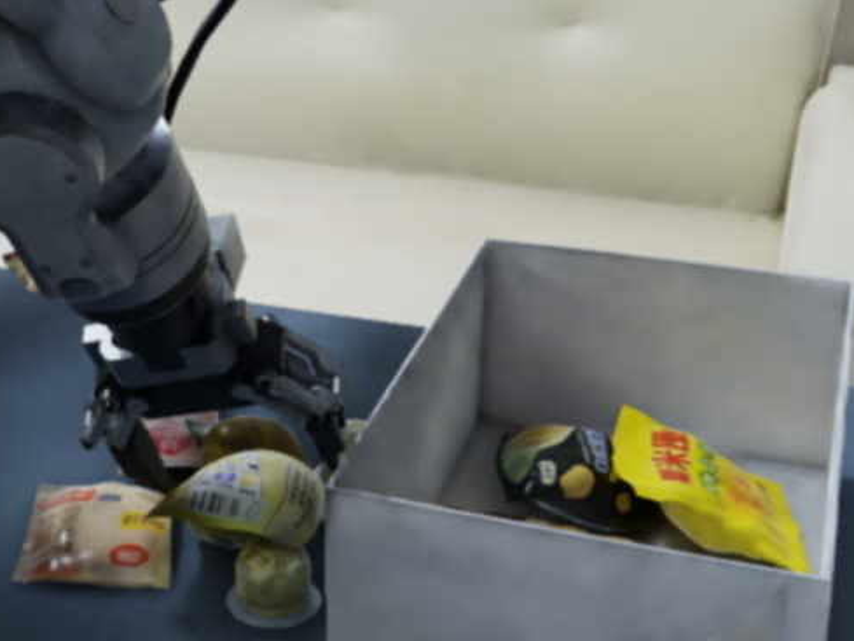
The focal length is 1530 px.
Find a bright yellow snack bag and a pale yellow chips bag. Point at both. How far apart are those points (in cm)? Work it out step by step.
Bright yellow snack bag: pixel (641, 454), depth ≈ 82.1 cm
Pale yellow chips bag: pixel (217, 509), depth ≈ 77.4 cm
Offset in the image plane ≈ 22.8 cm
Depth offset = 82.1 - 77.4 = 4.7 cm
Total distance = √(offset in the image plane² + depth offset²) = √(22.8² + 4.7²) = 23.3 cm
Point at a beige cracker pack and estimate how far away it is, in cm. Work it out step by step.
Location: (128, 556)
Opposite edges: (28, 529), (168, 537)
Apparent span = √((168 - 28)² + (537 - 529)²) = 140 px
Actual span ≈ 7.9 cm
Depth = focal length × actual span / apparent span = 1530 × 7.9 / 140 = 86.3 cm
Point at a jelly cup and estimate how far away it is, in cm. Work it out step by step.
Location: (287, 598)
Opposite edges: (266, 628), (288, 545)
Apparent span = √((288 - 266)² + (628 - 545)²) = 86 px
Actual span ≈ 4.3 cm
Depth = focal length × actual span / apparent span = 1530 × 4.3 / 86 = 76.5 cm
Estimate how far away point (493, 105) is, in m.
1.97
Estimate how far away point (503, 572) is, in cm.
63.7
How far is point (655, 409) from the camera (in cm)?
89.7
